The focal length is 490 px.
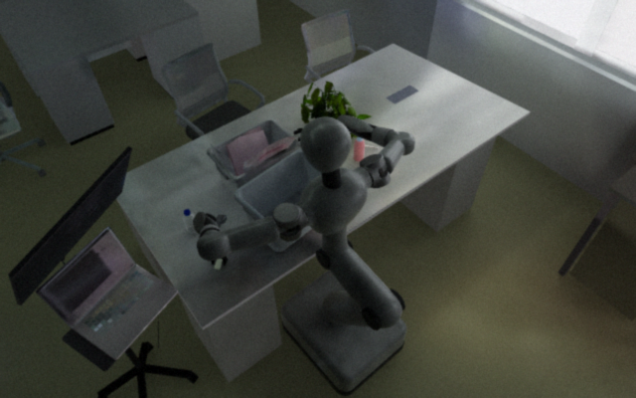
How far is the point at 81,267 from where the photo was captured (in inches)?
74.02

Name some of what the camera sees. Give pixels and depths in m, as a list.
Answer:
- green potted plant (320, 106): 2.771 m
- packet (286, 143): 2.451 m
- black laptop stand (137, 367): 2.600 m

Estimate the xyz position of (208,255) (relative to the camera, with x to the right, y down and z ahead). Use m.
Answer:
(-0.400, 0.205, 1.767)

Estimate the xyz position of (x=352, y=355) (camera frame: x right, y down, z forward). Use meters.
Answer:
(0.176, 0.803, 2.488)

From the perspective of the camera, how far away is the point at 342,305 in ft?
7.729

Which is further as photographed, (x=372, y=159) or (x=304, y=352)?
(x=304, y=352)

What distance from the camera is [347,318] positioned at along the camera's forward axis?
7.637ft

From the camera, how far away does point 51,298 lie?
5.914 ft

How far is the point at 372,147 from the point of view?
2.831m

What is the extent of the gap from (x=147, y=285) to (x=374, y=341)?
1.188 metres

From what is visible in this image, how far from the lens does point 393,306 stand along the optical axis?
207.0cm

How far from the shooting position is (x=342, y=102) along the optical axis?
2.711 meters

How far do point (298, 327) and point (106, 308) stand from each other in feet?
3.326

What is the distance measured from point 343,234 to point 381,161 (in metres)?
0.355

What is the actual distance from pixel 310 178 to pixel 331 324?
0.794 meters

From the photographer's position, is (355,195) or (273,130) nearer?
(355,195)

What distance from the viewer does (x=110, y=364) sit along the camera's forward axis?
184.0cm

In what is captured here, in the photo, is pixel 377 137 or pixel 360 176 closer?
pixel 360 176
